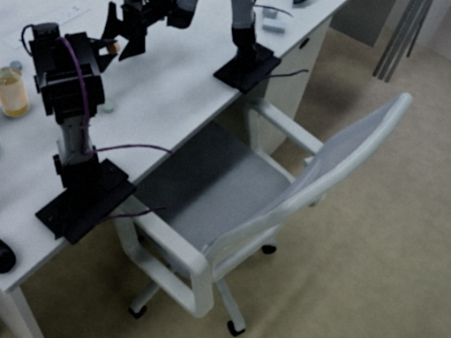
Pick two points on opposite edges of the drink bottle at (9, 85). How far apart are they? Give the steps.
Actual size ≈ 13.4 cm
Opposite edges: (4, 66), (17, 116)
Apparent size = sqrt((17 - 4)^2 + (116 - 66)^2) = 52 px
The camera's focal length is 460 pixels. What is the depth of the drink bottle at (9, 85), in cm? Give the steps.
Distance from the camera = focal length * actual size / apparent size = 460 * 13.4 / 52 = 118.5 cm
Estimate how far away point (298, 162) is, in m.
2.076
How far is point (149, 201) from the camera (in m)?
1.338
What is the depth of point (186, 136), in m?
1.151
